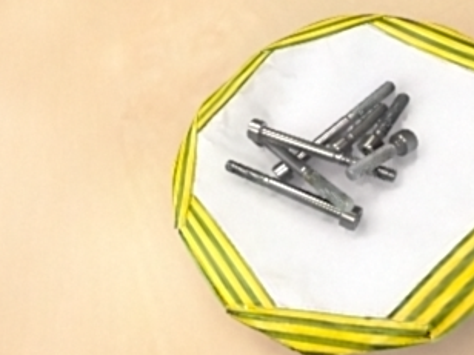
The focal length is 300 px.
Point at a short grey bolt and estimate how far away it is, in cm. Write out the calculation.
Position in the image: (360, 168)
Opposite edges: (346, 176), (415, 135)
Span in pixels = sqrt((415 - 346)**2 + (176 - 135)**2) = 80 px
Physical span ~ 3.2 cm
Distance from the camera = focal length * physical span / span in pixels = 300 * 3.2 / 80 = 12.0 cm
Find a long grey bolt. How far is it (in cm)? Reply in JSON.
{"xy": [262, 132], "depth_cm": 13.6}
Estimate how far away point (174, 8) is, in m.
0.264
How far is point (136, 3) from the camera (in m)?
0.295
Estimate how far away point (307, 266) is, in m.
0.115
